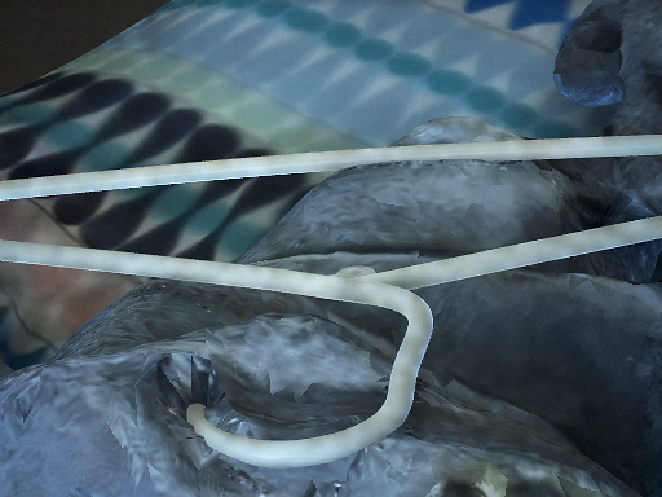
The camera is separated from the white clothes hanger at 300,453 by 564 mm.
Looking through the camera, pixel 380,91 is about 915 mm away.
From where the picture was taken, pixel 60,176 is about 802 mm away.
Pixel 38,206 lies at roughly 840 mm from the camera.
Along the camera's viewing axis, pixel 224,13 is 964 mm out.
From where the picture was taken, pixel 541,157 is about 772 mm away.
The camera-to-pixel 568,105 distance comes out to 908 mm.
